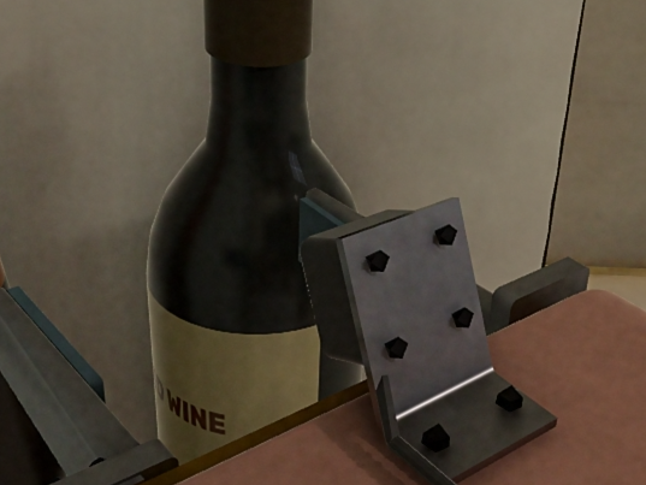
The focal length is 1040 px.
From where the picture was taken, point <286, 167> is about 31.7 centimeters away.
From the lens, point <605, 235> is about 68.8 centimeters away.
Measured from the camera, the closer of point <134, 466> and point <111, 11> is point <134, 466>.
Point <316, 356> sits 33.4 centimeters from the camera.
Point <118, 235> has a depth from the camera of 39.9 centimeters.
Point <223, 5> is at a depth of 29.3 centimeters.
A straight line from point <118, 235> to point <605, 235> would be 39.2 centimeters long.
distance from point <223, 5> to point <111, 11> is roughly 7.5 centimeters
